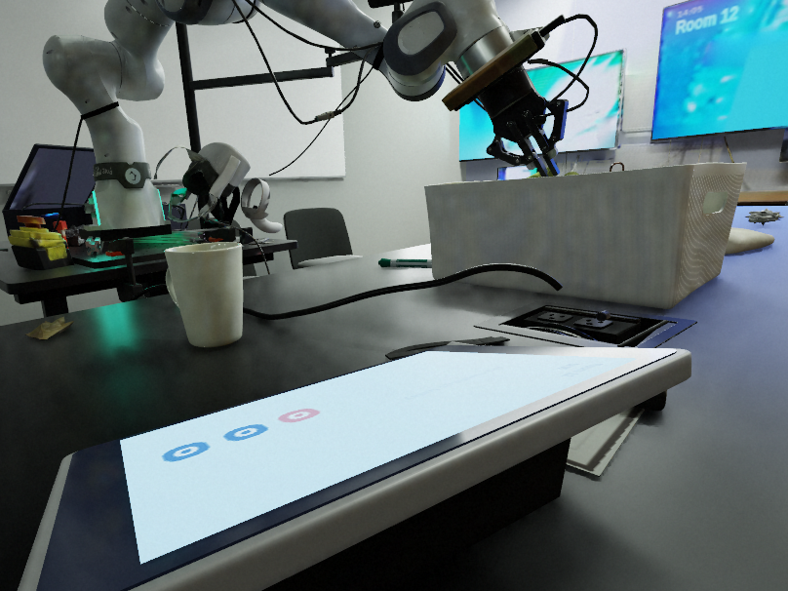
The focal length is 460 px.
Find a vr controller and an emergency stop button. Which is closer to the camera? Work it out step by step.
Vr controller: pixel (256, 217), depth: about 117.1 cm
Emergency stop button: pixel (25, 243), depth: about 89.4 cm
Compare the depths: 89.4 < 117.1
Closer to the camera: emergency stop button
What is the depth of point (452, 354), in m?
0.318
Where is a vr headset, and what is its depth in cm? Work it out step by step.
Position in the image: (226, 169)
Edge pixels: (169, 200), (230, 145)
Size in pixels = sqrt((230 - 169)^2 + (200 - 145)^2) = 82 px
Actual size: about 19.2 cm
Depth = focal length * actual size / size in pixels = 460 * 19.2 / 82 = 107.7 cm
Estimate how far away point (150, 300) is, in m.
0.779
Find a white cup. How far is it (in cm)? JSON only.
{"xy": [219, 305], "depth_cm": 49.4}
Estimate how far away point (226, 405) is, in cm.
36.9
